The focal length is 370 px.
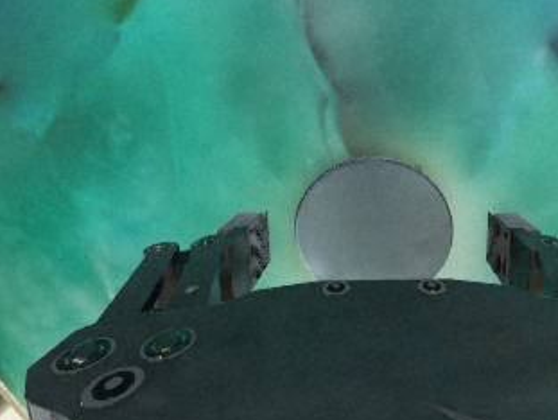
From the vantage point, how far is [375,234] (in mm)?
143

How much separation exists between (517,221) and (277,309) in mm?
75

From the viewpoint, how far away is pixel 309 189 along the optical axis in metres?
0.145

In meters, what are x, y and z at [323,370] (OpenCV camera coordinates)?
(0.007, 0.020, 0.047)

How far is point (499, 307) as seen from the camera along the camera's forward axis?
0.052 m

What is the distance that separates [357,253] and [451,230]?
39 millimetres

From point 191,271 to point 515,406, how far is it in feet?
0.211

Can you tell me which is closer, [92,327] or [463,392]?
[463,392]

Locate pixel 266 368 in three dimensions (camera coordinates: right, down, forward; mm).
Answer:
(0, 20, 50)

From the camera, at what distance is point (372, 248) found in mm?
146

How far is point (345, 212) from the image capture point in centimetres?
14.3

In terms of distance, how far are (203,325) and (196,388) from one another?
12 millimetres

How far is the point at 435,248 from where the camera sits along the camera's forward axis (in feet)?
0.457

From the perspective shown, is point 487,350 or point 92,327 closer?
point 487,350

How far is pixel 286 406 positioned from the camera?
4.4 centimetres

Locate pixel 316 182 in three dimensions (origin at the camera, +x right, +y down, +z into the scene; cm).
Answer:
(1.7, -1.0, 14.1)

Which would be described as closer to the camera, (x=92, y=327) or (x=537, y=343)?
(x=537, y=343)

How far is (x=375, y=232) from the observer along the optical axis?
0.143 m

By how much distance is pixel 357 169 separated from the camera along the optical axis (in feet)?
0.441

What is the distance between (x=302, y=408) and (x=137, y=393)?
0.019 meters

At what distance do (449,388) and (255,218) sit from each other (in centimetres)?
8.0
